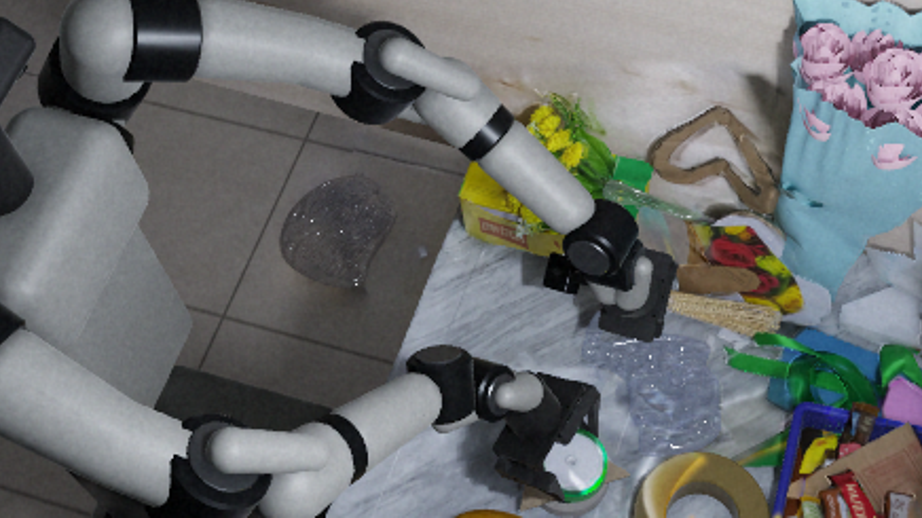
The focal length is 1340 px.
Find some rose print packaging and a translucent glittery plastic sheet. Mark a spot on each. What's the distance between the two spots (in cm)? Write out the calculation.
Rose print packaging: at (747, 242), depth ≈ 155.6 cm
Translucent glittery plastic sheet: at (662, 417), depth ≈ 154.4 cm
Offset in the image plane ≈ 22.5 cm
Depth offset = 155.6 - 154.4 = 1.2 cm
Straight-line distance = √(offset in the image plane² + depth offset²) = √(22.5² + 1.2²) = 22.5 cm
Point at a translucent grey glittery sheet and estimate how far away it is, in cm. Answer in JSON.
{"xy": [352, 216], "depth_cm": 250.4}
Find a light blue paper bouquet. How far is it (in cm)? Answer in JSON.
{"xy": [880, 134], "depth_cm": 124.2}
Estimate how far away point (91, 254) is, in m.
1.202
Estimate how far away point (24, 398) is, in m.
1.008
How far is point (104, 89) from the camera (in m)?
1.212
